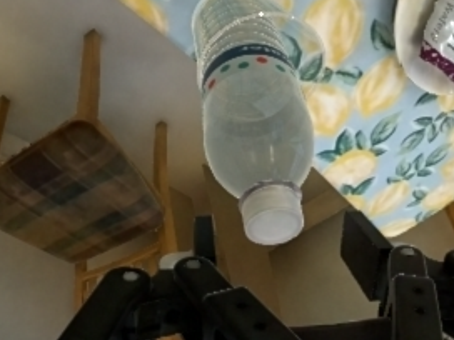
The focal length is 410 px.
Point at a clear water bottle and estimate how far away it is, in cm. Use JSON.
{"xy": [251, 122], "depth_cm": 20.3}
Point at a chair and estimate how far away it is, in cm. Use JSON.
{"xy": [77, 215], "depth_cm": 99.5}
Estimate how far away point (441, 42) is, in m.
0.33
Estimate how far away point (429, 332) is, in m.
0.08
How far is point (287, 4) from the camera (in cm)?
33.8
